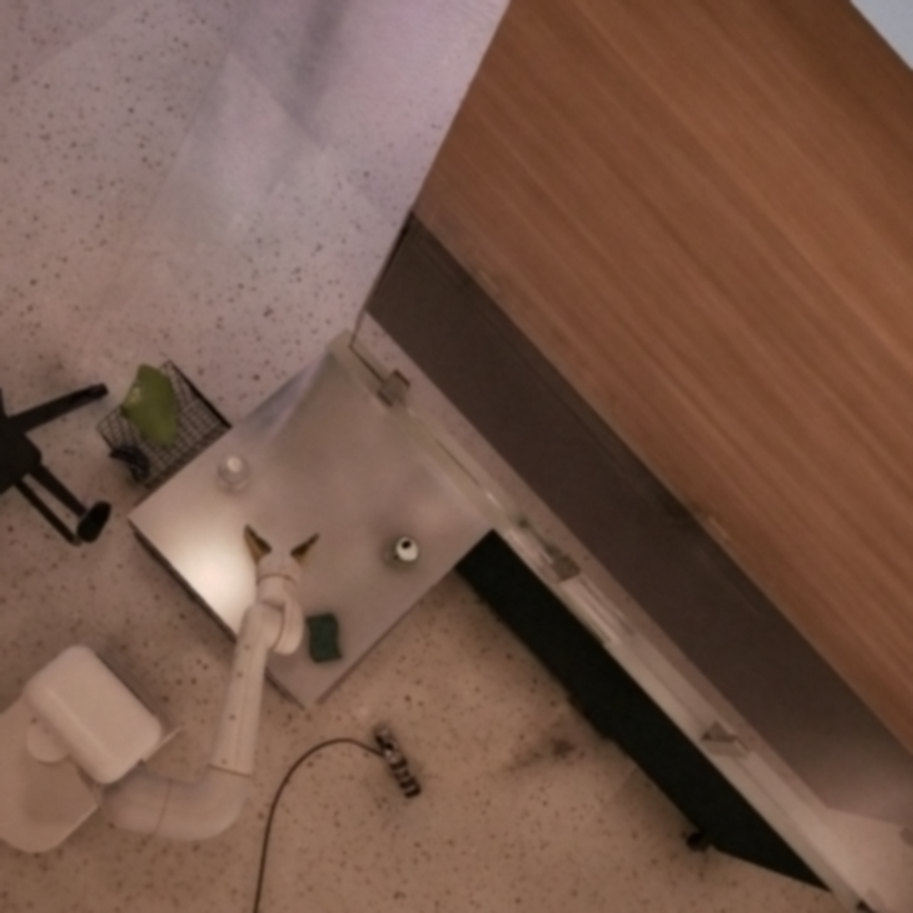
### From the camera's point of view, which is nearer: the banded cylinder seen at (397, 759) or the green can seen at (407, 547)?
green can

### Could a parallel gripper set to 0.4 metres close around the green bag seen at (150, 420)? Return a boolean.
true

### The chair seen at (23, 461) or the green bag seen at (150, 420): which one is nearer the camera?
chair

### Give me the direct distance from the chair seen at (23, 461) to the green can seen at (407, 547). (in meters) Just the number.
1.02

